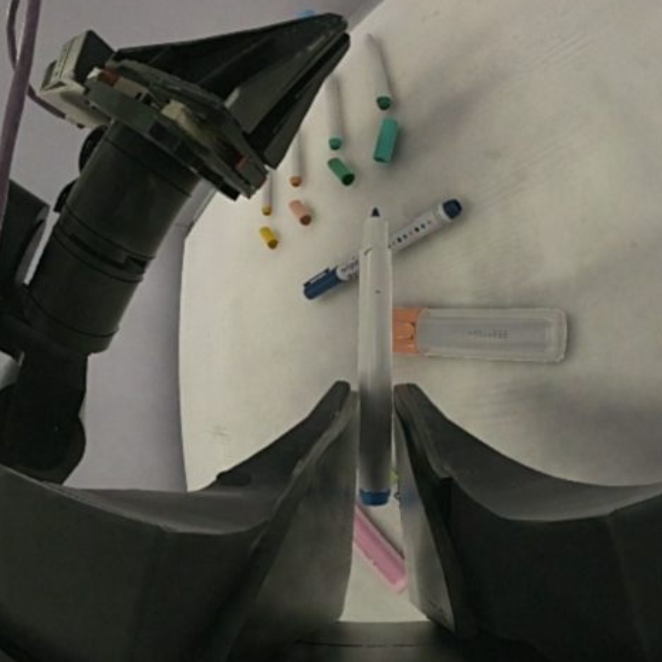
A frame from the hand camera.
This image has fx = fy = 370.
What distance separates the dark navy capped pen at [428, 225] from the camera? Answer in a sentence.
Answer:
From the viewpoint of this photo, the dark navy capped pen at [428, 225] is 19.3 cm away.
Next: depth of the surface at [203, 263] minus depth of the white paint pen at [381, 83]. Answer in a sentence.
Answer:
With the white paint pen at [381, 83] set to zero depth, the surface at [203, 263] sits at 34.5 cm.
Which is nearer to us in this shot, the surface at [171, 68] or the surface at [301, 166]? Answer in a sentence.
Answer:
Between the surface at [171, 68] and the surface at [301, 166], the one that comes first in depth is the surface at [171, 68].
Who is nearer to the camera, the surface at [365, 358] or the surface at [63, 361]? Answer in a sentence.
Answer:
For the surface at [365, 358] versus the surface at [63, 361], closer to the camera is the surface at [365, 358].
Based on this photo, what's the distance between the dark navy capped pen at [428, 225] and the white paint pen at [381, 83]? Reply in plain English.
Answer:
Straight-line distance, the dark navy capped pen at [428, 225] to the white paint pen at [381, 83]: 13.8 cm.
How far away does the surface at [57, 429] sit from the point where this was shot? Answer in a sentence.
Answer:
From where the picture was taken, the surface at [57, 429] is about 14.1 cm away.
